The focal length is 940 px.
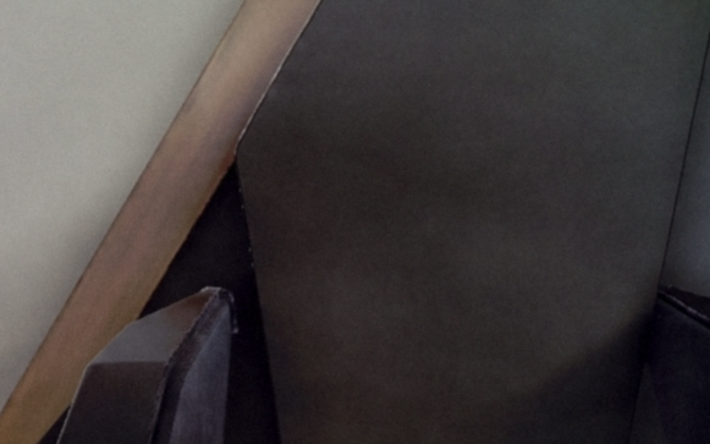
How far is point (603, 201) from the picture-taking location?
0.306 feet

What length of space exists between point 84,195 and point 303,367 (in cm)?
7.1

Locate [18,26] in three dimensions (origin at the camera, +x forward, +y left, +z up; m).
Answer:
(0.148, 0.054, 0.031)

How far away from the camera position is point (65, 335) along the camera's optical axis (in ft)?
0.401

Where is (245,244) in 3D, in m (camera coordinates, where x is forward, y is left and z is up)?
(0.122, 0.014, -0.003)

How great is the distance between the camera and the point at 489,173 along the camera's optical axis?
0.092 m

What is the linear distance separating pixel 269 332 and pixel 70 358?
37 mm

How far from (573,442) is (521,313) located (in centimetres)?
1.7

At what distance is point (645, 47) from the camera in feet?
0.286

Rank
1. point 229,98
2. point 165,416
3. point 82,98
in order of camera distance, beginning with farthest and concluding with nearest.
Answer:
1. point 82,98
2. point 229,98
3. point 165,416

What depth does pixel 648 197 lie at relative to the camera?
0.093 metres

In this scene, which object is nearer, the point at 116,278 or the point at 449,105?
the point at 449,105

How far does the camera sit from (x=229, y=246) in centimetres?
12.2

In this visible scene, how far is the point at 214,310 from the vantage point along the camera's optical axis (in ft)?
0.312

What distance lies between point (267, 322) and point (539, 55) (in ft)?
0.127

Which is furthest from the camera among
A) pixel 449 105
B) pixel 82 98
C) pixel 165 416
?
pixel 82 98

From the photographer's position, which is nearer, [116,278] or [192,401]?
[192,401]

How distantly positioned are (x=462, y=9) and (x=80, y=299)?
0.213 feet

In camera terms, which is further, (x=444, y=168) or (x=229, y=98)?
(x=229, y=98)

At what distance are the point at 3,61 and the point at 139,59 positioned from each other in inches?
0.87

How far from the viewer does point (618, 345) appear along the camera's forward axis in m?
0.099

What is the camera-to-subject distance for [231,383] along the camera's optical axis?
0.124 metres

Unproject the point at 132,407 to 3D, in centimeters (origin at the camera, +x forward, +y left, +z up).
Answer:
(6.8, 1.6, -1.4)
